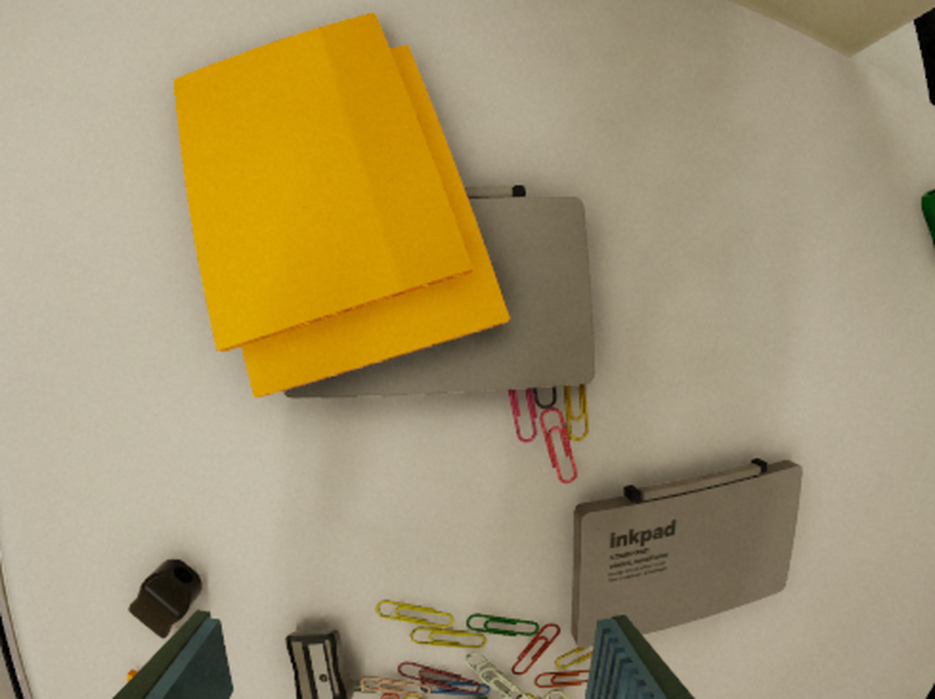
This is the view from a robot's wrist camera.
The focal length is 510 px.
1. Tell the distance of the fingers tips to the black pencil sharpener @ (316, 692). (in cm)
8.7 centimetres
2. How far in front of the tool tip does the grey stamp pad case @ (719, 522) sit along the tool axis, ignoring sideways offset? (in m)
0.059 metres
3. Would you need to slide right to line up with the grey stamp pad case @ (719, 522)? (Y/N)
Y
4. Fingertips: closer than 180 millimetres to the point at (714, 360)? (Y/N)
Y
